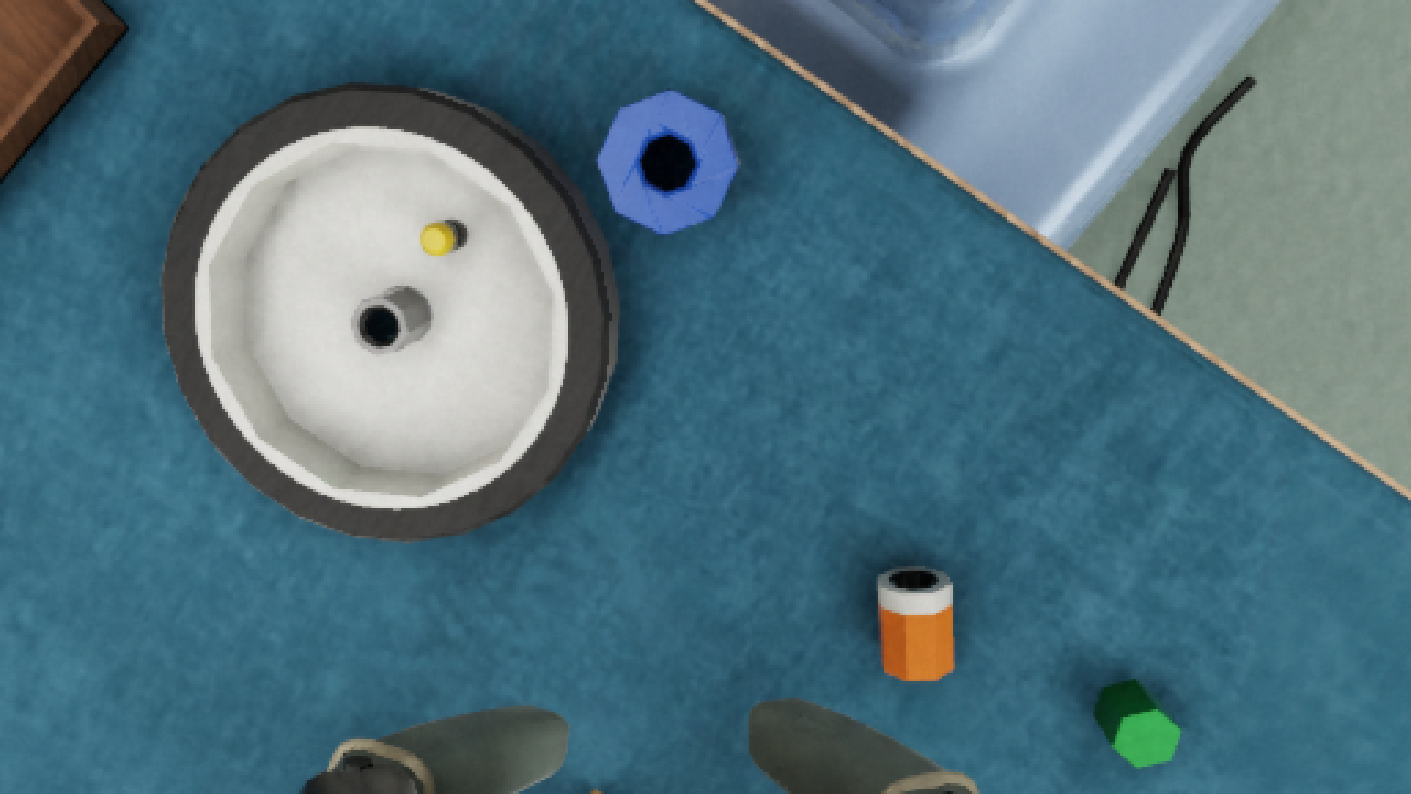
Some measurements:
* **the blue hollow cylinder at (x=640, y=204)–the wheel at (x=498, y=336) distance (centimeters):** 7.9
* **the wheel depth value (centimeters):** 34.0
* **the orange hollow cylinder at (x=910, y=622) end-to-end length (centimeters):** 3.7
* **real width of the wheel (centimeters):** 14.0
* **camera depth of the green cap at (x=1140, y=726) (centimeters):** 33.4
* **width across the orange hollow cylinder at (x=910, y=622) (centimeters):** 2.3
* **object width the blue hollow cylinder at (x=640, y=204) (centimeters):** 3.5
